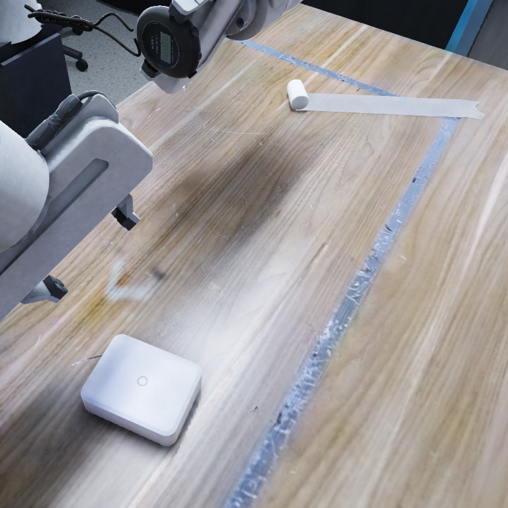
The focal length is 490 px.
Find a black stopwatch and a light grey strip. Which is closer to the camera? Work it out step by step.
Black stopwatch: pixel (183, 53), depth ≈ 44.8 cm
Light grey strip: pixel (419, 107), depth ≈ 82.9 cm
Comparison: 44.8 < 82.9
Closer to the camera: black stopwatch
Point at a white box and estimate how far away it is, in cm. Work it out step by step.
Position in the image: (149, 389)
Opposite edges: (95, 366), (190, 409)
Span in pixels = √((190 - 95)² + (409 - 366)²) = 104 px
Real span ≈ 10.0 cm
Distance from the camera = focal length × real span / span in pixels = 490 × 10.0 / 104 = 47.1 cm
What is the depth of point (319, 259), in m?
0.612
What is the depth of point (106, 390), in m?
0.464
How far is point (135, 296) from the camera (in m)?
0.567
